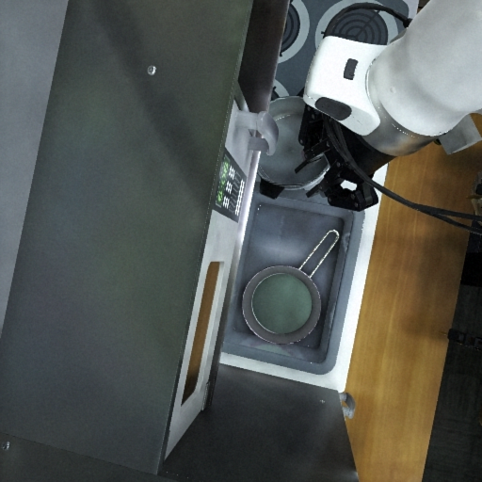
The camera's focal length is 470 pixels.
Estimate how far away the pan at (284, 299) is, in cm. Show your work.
Real size ~ 10.1 cm
Edges: (255, 274), (318, 290)
Apparent size = sqrt((318 - 255)**2 + (290 - 274)**2) = 65 px
Distance from the camera = focal length * real size / apparent size = 470 * 10.1 / 65 = 73.0 cm
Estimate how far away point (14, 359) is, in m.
0.35
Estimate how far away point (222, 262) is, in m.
0.46
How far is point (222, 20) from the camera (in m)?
0.34
